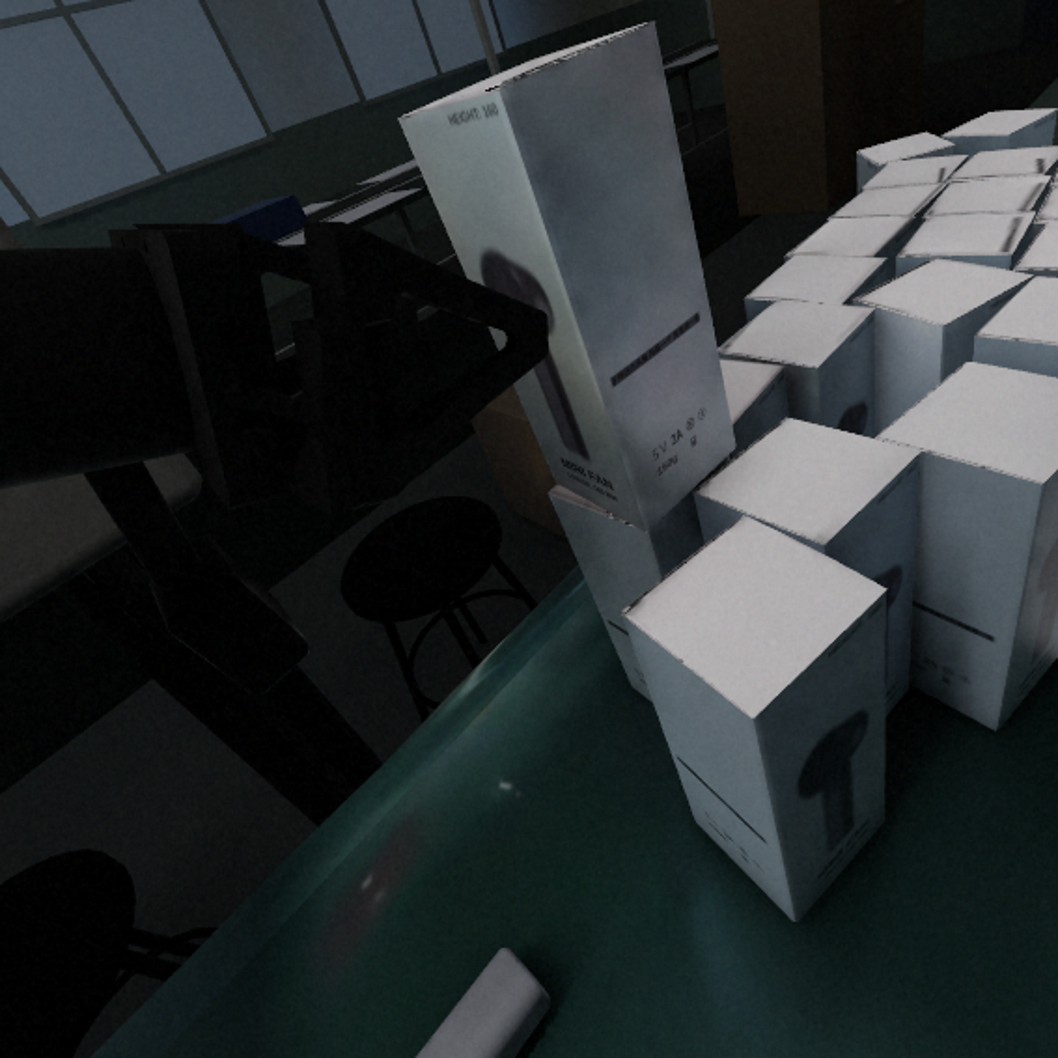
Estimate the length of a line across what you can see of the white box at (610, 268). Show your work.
True size ≈ 17.8 cm
Edges: (523, 63), (701, 479)
Size in the image = √((701 - 523)² + (479 - 63)²) = 452 px
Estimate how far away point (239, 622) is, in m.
0.192
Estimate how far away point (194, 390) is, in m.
0.150
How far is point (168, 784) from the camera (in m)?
1.452
